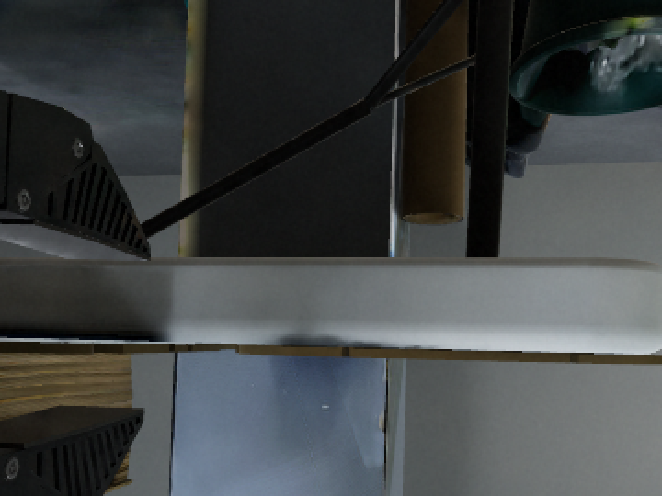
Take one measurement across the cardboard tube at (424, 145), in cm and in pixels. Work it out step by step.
Actual size ≈ 9.3 cm
Edges: (402, 145), (464, 146)
Apparent size = √((464 − 402)² + (146 − 145)²) = 62 px
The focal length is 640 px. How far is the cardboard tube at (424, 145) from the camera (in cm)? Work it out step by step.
Depth = focal length × actual size / apparent size = 640 × 9.3 / 62 = 96.0 cm
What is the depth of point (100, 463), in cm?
17.2
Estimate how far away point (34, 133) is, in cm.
13.6
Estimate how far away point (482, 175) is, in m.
0.457
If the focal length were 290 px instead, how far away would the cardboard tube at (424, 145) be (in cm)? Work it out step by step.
Depth = focal length × actual size / apparent size = 290 × 9.3 / 62 = 43.5 cm
